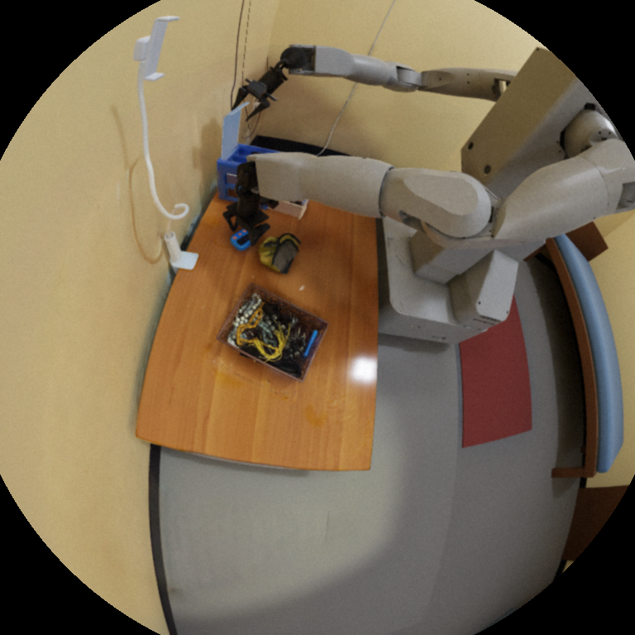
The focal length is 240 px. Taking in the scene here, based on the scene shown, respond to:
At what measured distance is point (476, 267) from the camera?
0.72 m

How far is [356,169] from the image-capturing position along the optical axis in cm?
33.0

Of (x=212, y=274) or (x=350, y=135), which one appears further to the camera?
(x=350, y=135)

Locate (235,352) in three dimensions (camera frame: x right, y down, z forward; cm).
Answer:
(-19.9, 8.5, 56.3)

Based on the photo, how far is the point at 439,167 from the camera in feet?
4.12

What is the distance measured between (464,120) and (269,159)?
135.3cm

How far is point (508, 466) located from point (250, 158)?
1.75 m

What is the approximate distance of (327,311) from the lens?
2.174 ft

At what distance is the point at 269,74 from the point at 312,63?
132 mm

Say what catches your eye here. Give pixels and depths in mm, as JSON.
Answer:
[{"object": "brown plastic basket", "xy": [246, 292], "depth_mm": 554}, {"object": "white gooseneck stand", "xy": [177, 262], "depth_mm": 596}]

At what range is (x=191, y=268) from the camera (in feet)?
1.99

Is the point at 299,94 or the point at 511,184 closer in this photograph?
the point at 511,184

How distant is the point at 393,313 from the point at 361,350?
19.6cm

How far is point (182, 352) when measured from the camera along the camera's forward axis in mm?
528

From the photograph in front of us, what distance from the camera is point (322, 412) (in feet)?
1.84

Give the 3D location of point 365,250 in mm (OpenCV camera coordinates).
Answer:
(158, -224, 780)

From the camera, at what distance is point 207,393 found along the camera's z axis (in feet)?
1.67

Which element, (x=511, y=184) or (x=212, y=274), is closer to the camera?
(x=511, y=184)
